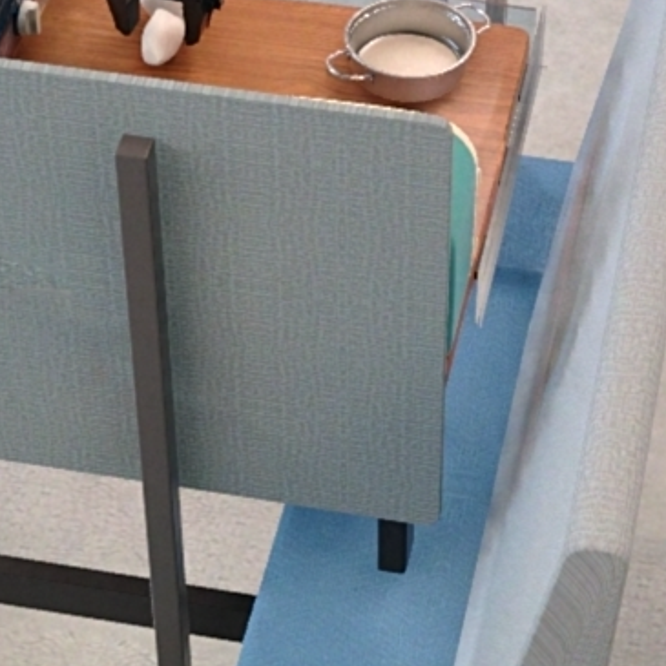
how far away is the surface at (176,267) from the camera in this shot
5.6 feet
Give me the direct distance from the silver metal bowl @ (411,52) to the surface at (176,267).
1.3 feet
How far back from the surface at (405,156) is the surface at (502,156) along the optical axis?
1.1 feet
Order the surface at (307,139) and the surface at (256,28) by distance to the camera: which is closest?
the surface at (307,139)
